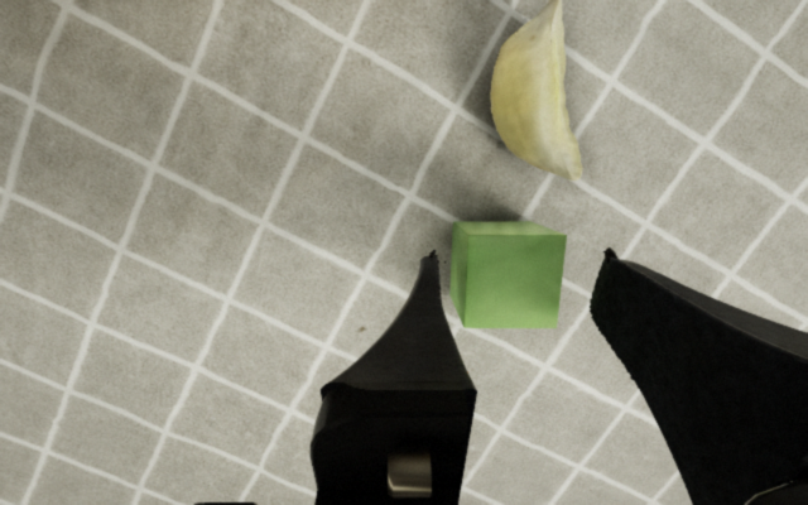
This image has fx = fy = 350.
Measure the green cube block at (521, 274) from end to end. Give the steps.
True size ≈ 4.3 cm
Edges: (451, 274), (562, 274)
Size in the image = 562 - 451 = 111 px
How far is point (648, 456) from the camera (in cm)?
17.8
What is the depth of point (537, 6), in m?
0.129
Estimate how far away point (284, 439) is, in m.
0.172
